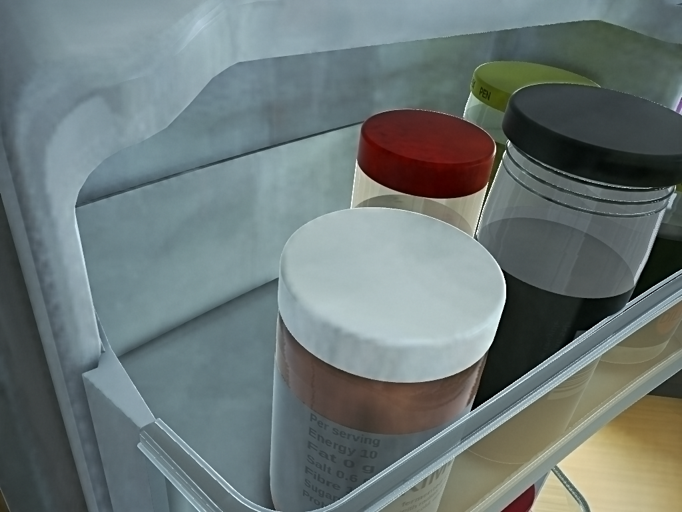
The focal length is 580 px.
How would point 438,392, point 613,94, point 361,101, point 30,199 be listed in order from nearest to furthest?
1. point 30,199
2. point 438,392
3. point 613,94
4. point 361,101

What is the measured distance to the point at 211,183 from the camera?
30.7 cm

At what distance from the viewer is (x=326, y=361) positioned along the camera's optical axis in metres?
0.172

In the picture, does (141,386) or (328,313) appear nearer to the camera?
(328,313)

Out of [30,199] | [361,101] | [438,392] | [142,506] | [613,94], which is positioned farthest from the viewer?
[361,101]

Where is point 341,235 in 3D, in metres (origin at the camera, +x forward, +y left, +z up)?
(0.200, 0.000, 0.007)

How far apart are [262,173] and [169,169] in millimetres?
58

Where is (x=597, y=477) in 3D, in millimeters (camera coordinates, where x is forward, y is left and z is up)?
(2048, -901, -777)

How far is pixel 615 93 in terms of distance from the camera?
0.230m

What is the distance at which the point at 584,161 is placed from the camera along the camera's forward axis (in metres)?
0.186

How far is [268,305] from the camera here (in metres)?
0.365

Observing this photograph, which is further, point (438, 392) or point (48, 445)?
point (48, 445)

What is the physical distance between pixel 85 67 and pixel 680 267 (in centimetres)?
28.6

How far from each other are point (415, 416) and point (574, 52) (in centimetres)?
30.7

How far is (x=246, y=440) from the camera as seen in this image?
0.915ft

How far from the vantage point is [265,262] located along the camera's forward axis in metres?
0.369

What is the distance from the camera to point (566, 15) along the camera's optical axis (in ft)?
0.966

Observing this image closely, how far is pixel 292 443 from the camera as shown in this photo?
20.5 centimetres

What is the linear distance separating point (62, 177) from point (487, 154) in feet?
0.601

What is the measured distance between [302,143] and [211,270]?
0.090 metres

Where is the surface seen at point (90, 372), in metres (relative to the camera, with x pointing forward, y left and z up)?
(0.184, 0.079, -0.037)

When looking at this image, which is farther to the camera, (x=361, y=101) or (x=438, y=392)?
(x=361, y=101)

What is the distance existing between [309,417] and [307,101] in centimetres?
19.8
